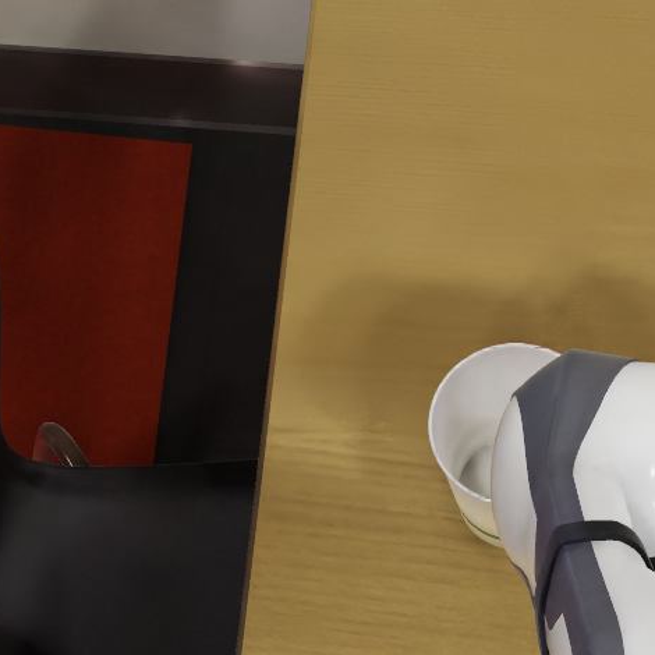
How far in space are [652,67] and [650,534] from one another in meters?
0.59

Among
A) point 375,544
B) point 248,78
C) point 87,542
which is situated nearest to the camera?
point 375,544

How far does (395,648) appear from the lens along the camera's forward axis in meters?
1.63

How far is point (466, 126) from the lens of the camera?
1739mm

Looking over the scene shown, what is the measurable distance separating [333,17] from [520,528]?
620 millimetres

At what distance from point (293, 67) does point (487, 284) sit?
78.8cm

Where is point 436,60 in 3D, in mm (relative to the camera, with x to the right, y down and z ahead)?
(61, -149, 1756)

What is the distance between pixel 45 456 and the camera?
79.75 inches

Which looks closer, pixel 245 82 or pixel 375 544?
pixel 375 544

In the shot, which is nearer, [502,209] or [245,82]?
[502,209]

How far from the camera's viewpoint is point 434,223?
1.72m

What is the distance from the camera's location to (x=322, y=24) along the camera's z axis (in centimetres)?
176.8

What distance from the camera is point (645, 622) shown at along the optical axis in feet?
3.49

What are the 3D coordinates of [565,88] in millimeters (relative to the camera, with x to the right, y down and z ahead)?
(132, -133, 1745)

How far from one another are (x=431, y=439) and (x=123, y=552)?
42.8 cm

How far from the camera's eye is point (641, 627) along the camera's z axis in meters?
1.06

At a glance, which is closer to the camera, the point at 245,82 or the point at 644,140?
the point at 644,140

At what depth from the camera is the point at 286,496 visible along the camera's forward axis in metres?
1.66

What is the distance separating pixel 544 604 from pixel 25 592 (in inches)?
33.20

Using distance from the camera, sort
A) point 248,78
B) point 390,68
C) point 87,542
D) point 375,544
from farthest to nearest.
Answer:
point 248,78, point 87,542, point 390,68, point 375,544

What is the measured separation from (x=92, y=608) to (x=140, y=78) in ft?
2.23

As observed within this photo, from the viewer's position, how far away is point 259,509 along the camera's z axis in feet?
5.44

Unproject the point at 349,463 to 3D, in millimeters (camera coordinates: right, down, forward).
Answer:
(11, 72, 1667)
